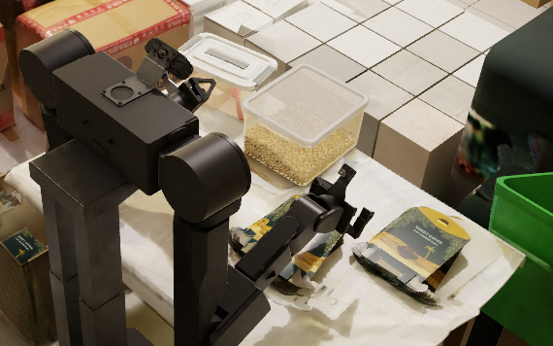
Which is at a greater distance from the camera, the white lid at (203,47) or the point at (55,144)?
the white lid at (203,47)
Which is at a greater distance from the camera, the point at (488,82) or the point at (454,226)?
the point at (488,82)
Which is at a greater distance from the camera, the point at (523,197) or the point at (217,275)?
the point at (523,197)
Which is at a greater distance from the camera, the point at (370,139) or the point at (35,279)?
the point at (370,139)
Estimate the true distance between the point at (523,197) and the white lid at (203,47). [m]
0.9 m
